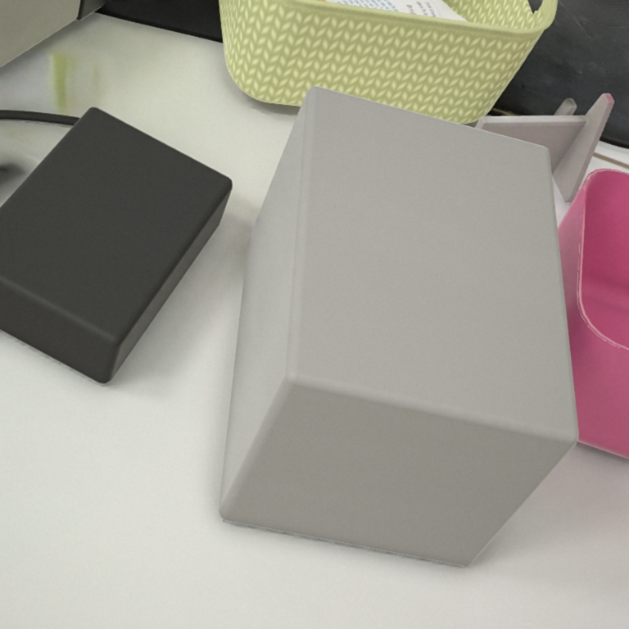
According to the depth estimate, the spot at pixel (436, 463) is 47.7 centimetres from the camera.
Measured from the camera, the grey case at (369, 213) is 50.0 centimetres away.
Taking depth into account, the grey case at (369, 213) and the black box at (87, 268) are 12.8 centimetres apart.
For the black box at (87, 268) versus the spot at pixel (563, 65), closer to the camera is the black box at (87, 268).
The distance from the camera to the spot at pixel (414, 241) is 49.8 centimetres.
